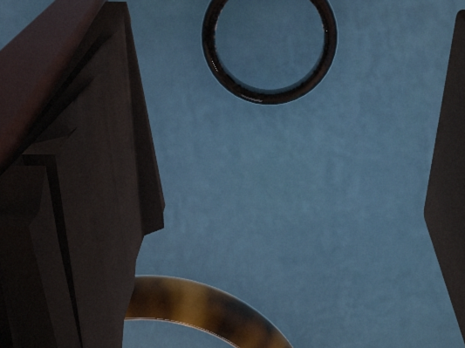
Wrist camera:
How far off is the black ring from whoever took this picture, in inches? Answer in JSON.
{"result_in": 4}

How far would the fingers have to move in a straight line to touch pixel 193,309, in inches? Answer in JSON.
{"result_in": 2}

Is pixel 147,293 positioned to the left or right of the gripper in this frame? Answer in JSON.
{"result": "left"}

how much further does the gripper need to advance to be level with pixel 147,293
In inches, please. Answer in JSON.
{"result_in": 1}

distance camera pixel 166,313
In inches, please. Answer in JSON.
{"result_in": 5}

